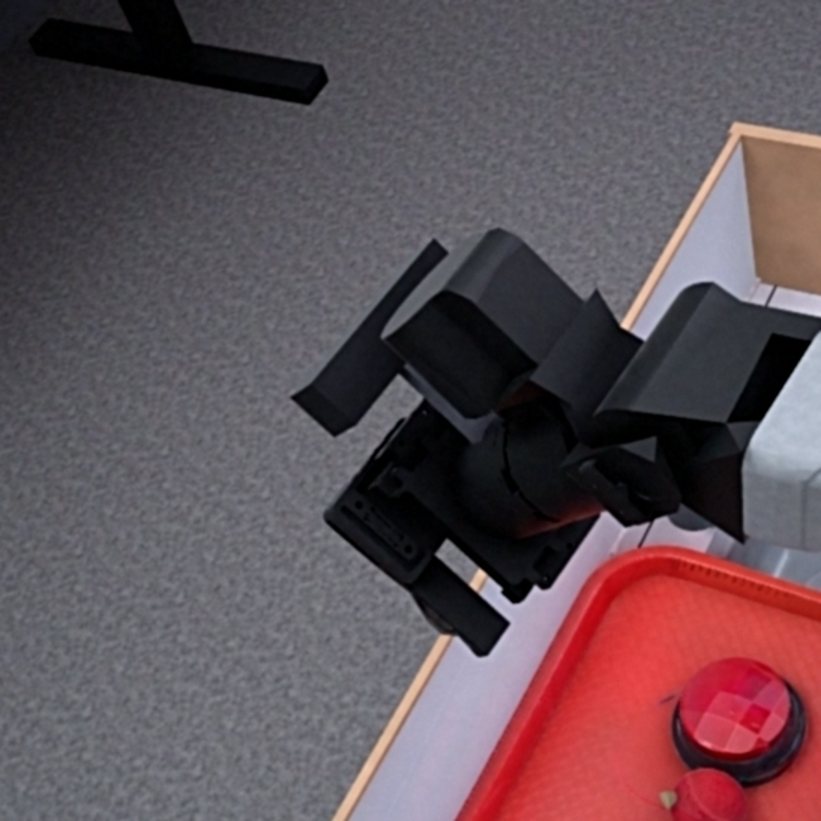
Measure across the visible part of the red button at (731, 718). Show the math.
Physical span: about 8.5 cm
Edges: (678, 701), (804, 741)
Span in pixels = sqrt((804 - 678)^2 + (741 - 701)^2) = 132 px
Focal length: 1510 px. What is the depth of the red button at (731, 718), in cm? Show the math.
Depth = focal length * physical span / span in pixels = 1510 * 8.5 / 132 = 97.2 cm
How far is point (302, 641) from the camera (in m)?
2.03
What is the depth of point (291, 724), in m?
1.96
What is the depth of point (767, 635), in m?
1.03
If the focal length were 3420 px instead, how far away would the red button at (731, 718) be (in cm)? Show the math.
Depth = focal length * physical span / span in pixels = 3420 * 8.5 / 132 = 220.2 cm
